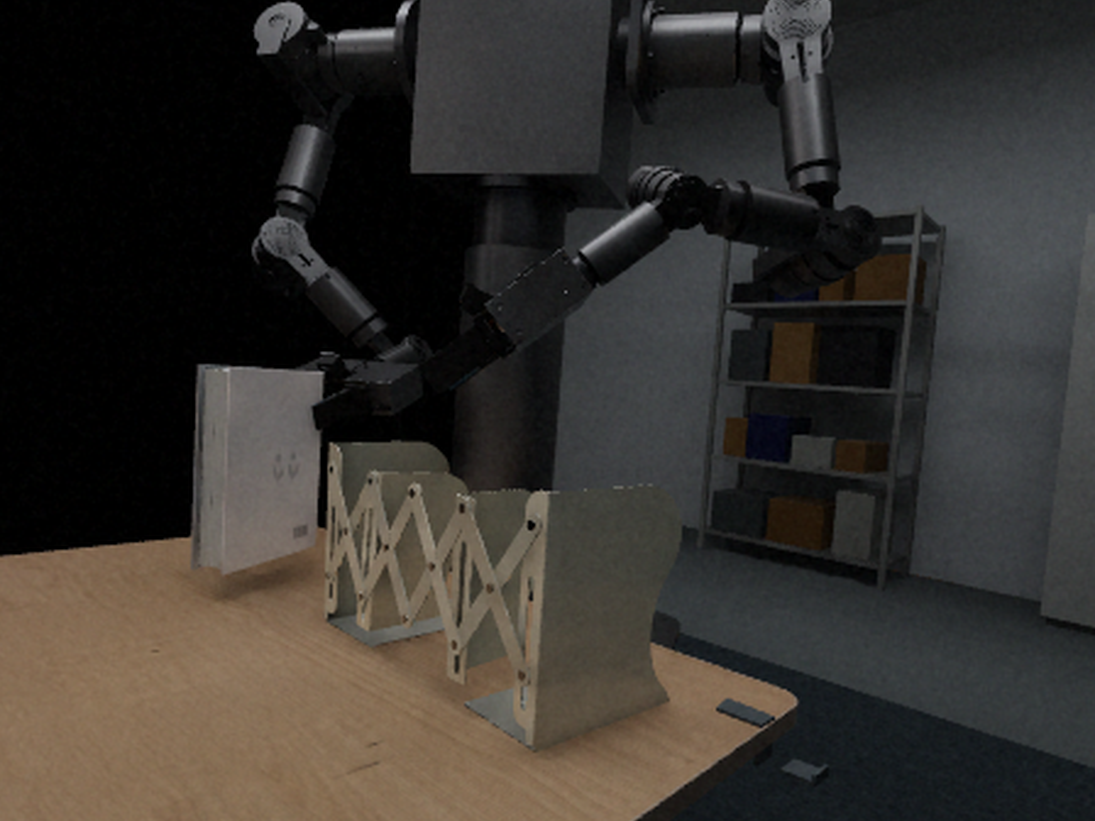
The white hardcover book at column 267, row 487 less wide than 300 millimeters? yes
what depth is the white hardcover book at column 267, row 487 at
Measure in millimeters. Tell me briefly. Estimated at 755 millimeters.
Work out how long the white hardcover book at column 267, row 487 is. Measure in millimeters. Tell me briefly. Around 209 millimeters long.
